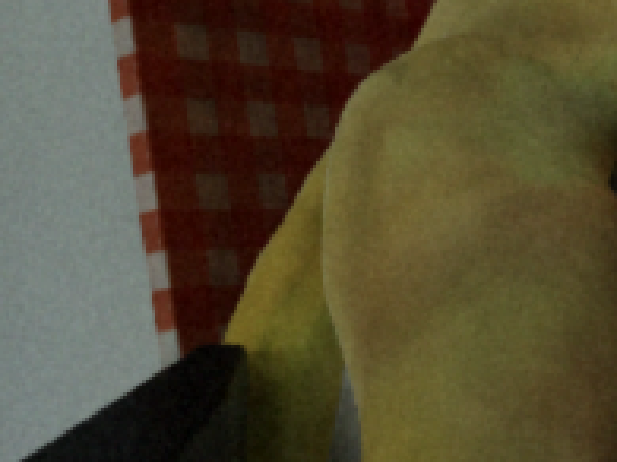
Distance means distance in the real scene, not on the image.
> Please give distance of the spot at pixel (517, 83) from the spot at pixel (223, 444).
A string stretched from the spot at pixel (517, 83) to the spot at pixel (223, 444) would measure 3.9 centimetres.
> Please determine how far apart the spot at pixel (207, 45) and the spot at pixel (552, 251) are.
Going straight from the spot at pixel (207, 45) to the spot at pixel (552, 251) covers 10.2 centimetres.
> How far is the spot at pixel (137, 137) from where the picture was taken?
The distance between the lens and the spot at pixel (137, 137) is 15.4 centimetres.
